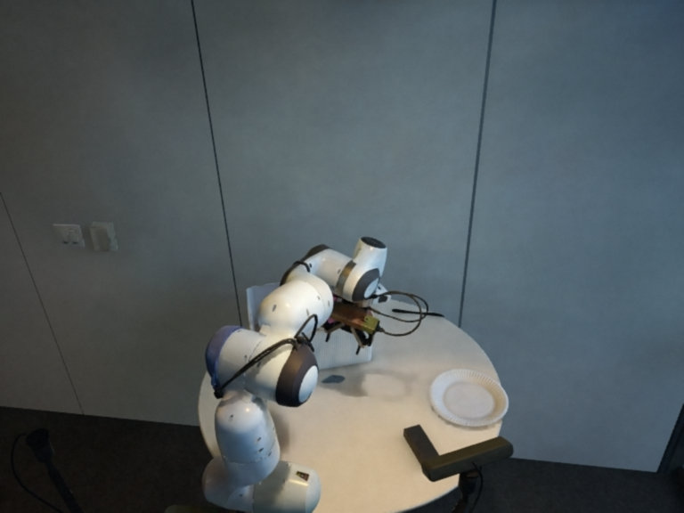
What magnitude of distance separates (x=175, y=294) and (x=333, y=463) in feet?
4.436

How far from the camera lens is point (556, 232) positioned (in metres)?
2.076

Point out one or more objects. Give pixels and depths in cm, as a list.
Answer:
- white paper plate (475, 403): 159.8 cm

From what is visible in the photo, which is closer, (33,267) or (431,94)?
(431,94)

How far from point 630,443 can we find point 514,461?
53.5cm

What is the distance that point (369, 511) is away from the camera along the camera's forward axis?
4.308 ft

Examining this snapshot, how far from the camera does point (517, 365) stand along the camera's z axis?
2.432m

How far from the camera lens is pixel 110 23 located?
75.33 inches

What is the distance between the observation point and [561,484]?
8.537 ft

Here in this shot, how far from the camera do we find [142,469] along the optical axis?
2.732 meters

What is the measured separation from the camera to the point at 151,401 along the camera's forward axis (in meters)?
2.908

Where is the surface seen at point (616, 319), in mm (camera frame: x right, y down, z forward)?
(1116, 255, 2235)

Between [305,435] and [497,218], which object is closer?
[305,435]

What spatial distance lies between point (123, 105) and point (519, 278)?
1.671 m

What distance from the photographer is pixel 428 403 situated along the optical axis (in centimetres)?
160.9

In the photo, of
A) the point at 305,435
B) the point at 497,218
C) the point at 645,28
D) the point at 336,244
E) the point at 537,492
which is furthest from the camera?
the point at 537,492

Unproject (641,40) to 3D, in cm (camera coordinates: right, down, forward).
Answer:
(92.8, -66.9, 170.4)

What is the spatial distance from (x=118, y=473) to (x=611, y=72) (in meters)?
2.747
